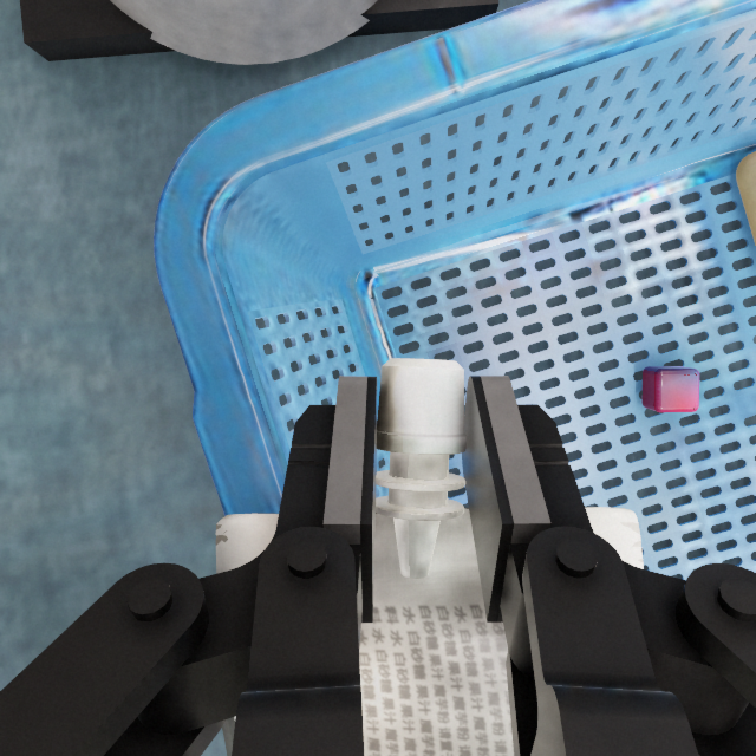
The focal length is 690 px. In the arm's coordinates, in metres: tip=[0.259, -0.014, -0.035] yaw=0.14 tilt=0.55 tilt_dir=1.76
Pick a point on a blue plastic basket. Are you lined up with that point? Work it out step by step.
Blue plastic basket: at (261, 195)
Where the gripper would land: (420, 432)
Error right in the picture ≈ -0.040 m
Error up in the picture ≈ 0.054 m
Picture right, in the arm's axes = (cos(yaw), sin(yaw)) = (cos(0.14), sin(0.14)) = (0.990, 0.140)
Picture up, in the arm's axes = (-sin(yaw), cos(yaw)) = (-0.140, 0.990)
Move = error right × picture right + error up × picture up = -0.040 × (0.990, 0.140) + 0.054 × (-0.140, 0.990) = (-0.047, 0.048) m
Target = tip + move = (0.259, -0.014) + (-0.047, 0.048) = (0.212, 0.034) m
Length of the move = √((-0.047)² + 0.048²) = 0.067 m
Lined up (within 0.02 m)? 0.067 ≥ 0.02, so no
